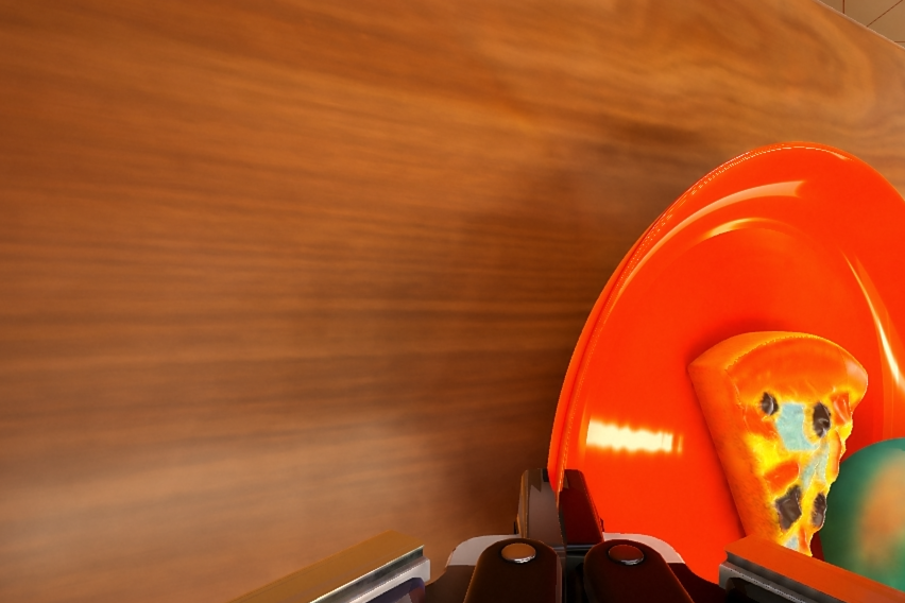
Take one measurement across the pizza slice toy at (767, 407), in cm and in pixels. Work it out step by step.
Actual size: about 5.4 cm
Endpoints: (736, 506), (791, 332)
Size in the image = sqrt((791 - 736)^2 + (506 - 332)^2) = 182 px
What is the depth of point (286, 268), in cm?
13.0
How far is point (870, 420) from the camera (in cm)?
19.4
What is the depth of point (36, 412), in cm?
10.6
